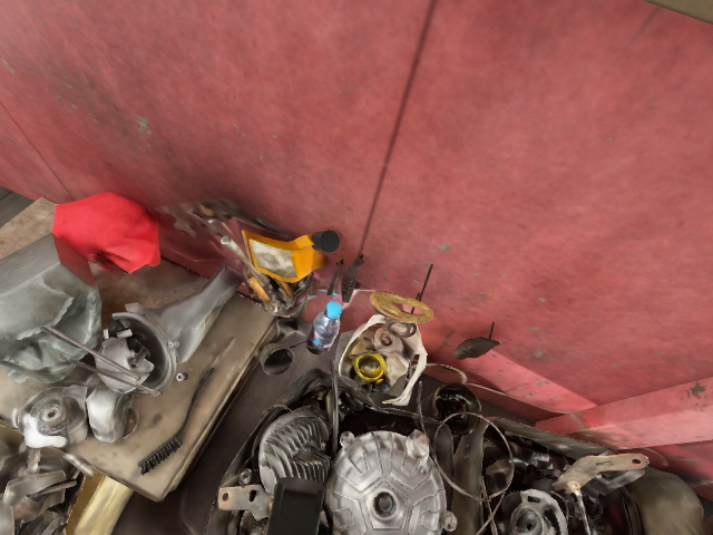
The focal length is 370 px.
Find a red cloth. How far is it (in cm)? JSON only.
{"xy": [127, 240], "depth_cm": 63.3}
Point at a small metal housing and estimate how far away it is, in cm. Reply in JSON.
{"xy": [118, 421], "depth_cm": 54.9}
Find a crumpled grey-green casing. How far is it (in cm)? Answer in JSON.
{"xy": [33, 304], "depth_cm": 49.7}
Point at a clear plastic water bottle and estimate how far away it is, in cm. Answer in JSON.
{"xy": [320, 333], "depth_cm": 63.4}
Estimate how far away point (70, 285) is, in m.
0.523
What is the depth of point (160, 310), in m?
0.589
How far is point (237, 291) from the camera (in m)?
0.824
